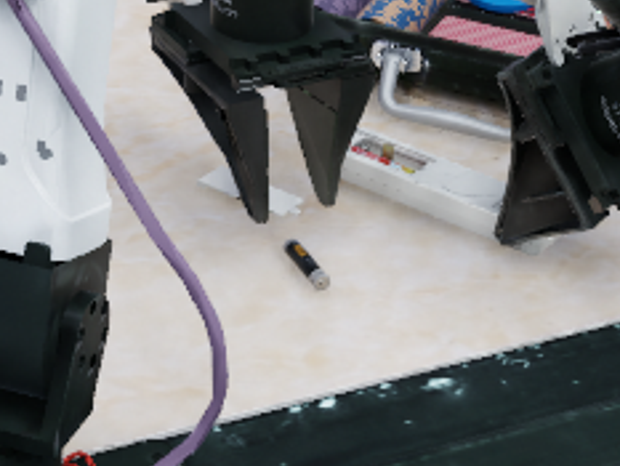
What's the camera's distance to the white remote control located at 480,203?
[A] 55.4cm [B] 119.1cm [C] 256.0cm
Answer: B
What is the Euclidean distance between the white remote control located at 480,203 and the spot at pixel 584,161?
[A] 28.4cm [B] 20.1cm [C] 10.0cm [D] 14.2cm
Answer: C
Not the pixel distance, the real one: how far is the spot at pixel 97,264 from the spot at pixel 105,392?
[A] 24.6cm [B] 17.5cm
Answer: B
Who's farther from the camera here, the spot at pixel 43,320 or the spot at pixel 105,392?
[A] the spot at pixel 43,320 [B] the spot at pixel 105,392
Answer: B
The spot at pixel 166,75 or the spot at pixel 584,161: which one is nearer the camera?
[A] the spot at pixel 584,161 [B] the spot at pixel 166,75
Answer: A
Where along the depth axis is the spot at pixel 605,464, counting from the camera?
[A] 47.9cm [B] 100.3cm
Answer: B
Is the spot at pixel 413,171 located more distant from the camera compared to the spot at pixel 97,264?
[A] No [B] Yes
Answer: B
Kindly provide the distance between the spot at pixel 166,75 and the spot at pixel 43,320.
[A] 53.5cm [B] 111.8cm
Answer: A
